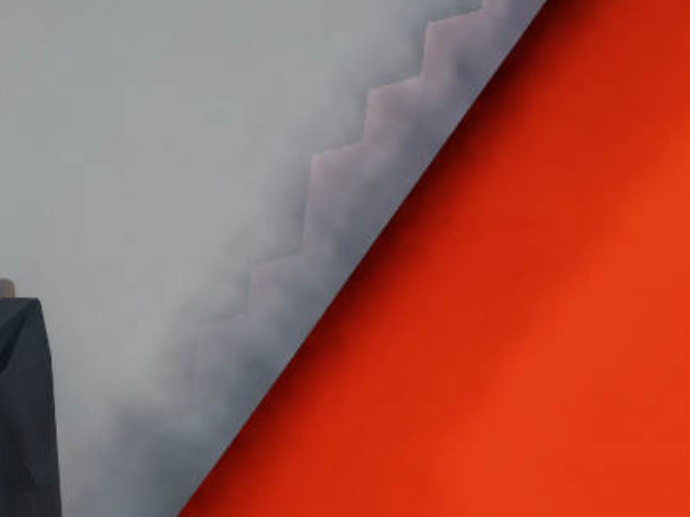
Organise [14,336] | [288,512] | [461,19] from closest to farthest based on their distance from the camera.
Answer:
[14,336] → [461,19] → [288,512]

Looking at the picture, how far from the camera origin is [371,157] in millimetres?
129

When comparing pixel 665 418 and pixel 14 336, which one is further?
pixel 665 418

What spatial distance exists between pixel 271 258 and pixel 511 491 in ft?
0.122

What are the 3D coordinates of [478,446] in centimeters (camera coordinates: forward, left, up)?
(13.9, -1.5, -2.1)

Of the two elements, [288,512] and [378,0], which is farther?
[288,512]

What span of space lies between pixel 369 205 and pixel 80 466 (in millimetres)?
41

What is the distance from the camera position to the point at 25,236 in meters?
0.142

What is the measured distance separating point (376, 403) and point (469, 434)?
12mm

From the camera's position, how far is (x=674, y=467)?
0.130m

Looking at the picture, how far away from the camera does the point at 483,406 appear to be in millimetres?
140

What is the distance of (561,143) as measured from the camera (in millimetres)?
138

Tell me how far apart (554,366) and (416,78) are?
0.116 feet

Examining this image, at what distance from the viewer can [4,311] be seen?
0.241ft

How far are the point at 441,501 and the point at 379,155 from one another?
1.60 inches

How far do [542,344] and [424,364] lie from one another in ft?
0.046

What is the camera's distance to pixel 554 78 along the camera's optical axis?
0.138 meters

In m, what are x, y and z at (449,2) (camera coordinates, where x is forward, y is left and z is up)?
(0.124, -0.010, 0.025)

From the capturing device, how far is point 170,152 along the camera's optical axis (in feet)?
0.440

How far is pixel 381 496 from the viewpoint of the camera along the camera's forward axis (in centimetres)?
14.4

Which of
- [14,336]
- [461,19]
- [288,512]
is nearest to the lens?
[14,336]

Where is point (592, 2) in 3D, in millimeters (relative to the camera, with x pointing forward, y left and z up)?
(137, -27, 28)

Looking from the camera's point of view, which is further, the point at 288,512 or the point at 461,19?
the point at 288,512
